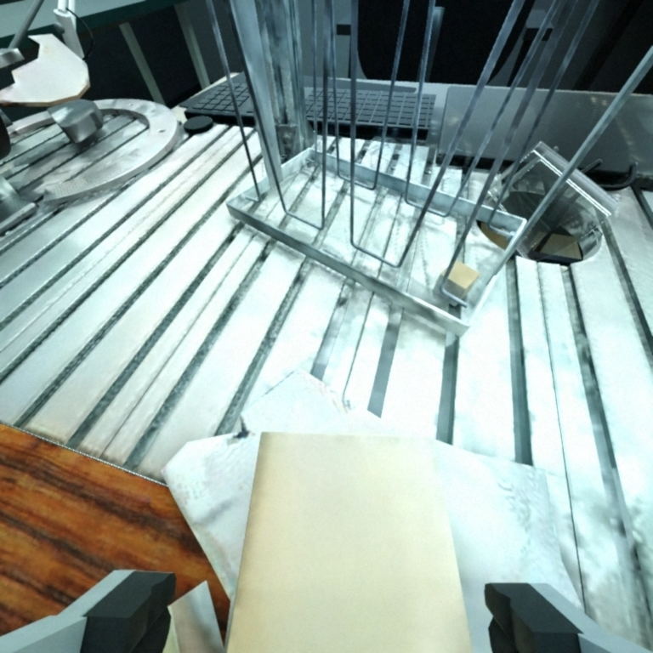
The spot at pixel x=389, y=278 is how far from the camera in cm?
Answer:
That's 20.8 centimetres.
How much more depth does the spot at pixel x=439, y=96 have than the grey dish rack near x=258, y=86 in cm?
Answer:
Around 23.0 centimetres, I think.
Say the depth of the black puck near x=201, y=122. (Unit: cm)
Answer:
It's roughly 36.4 centimetres from the lens.
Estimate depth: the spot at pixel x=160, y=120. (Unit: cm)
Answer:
The spot at pixel x=160, y=120 sits about 36.7 centimetres away.
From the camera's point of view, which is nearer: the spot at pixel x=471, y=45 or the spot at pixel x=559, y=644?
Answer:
The spot at pixel x=559, y=644 is nearer.
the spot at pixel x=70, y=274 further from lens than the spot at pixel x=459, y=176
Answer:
no
